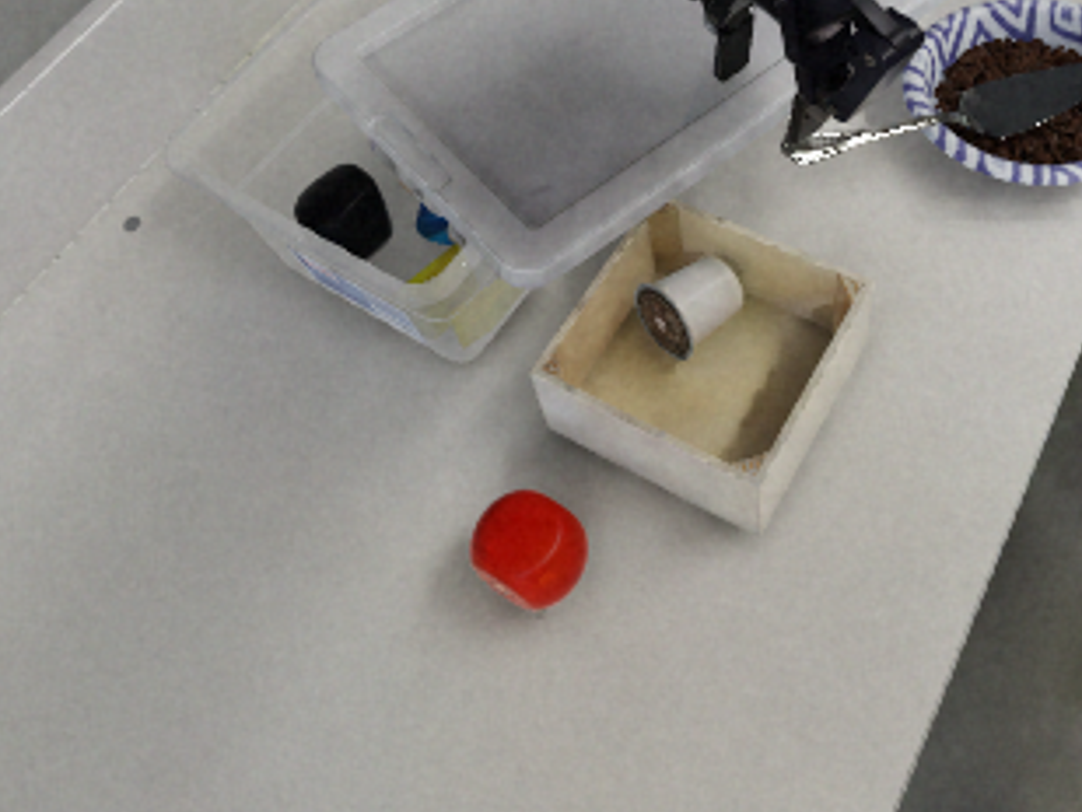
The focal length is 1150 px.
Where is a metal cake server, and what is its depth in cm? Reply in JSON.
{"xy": [1038, 96], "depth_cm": 69.5}
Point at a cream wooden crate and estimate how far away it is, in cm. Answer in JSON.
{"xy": [656, 414], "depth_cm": 63.3}
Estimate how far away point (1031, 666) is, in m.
1.359
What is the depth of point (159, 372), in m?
0.695
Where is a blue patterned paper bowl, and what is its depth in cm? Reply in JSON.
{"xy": [954, 36], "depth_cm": 73.0}
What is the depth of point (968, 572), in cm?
57.2
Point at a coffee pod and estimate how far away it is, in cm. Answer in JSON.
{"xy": [681, 299], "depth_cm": 62.3}
